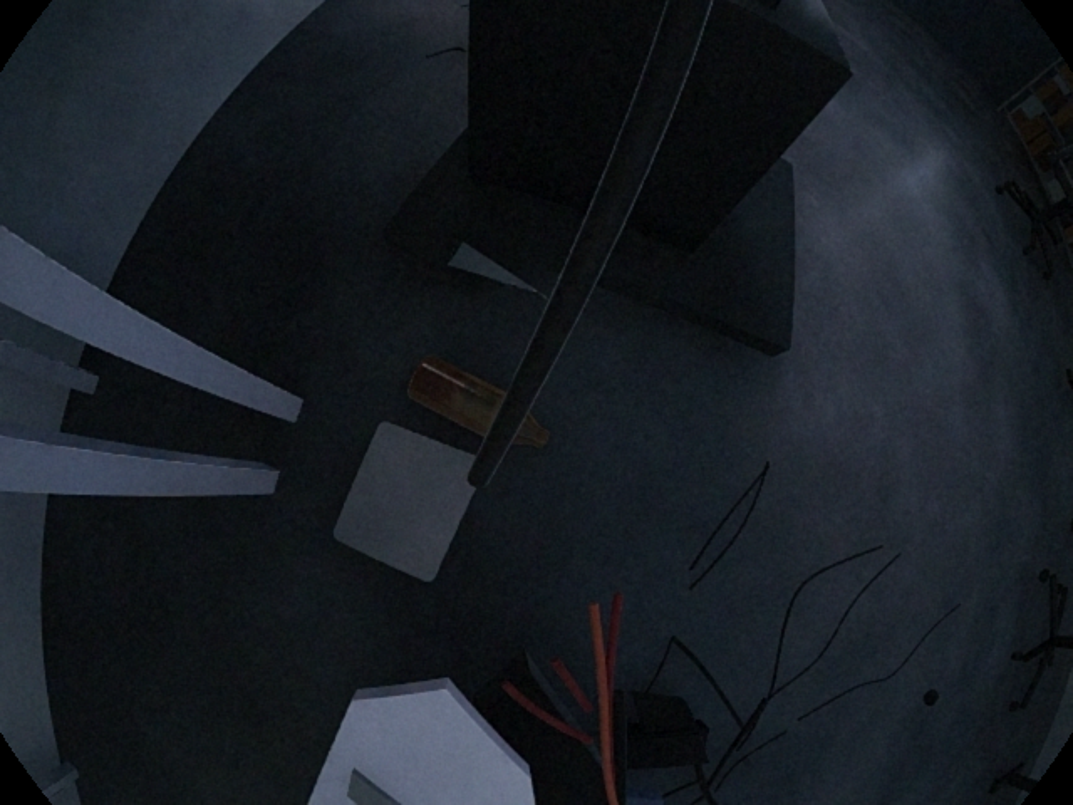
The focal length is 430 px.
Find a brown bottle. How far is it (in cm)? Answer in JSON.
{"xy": [425, 386], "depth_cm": 58.2}
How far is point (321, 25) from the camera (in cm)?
78.6
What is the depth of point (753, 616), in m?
0.645
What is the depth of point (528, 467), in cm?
64.8
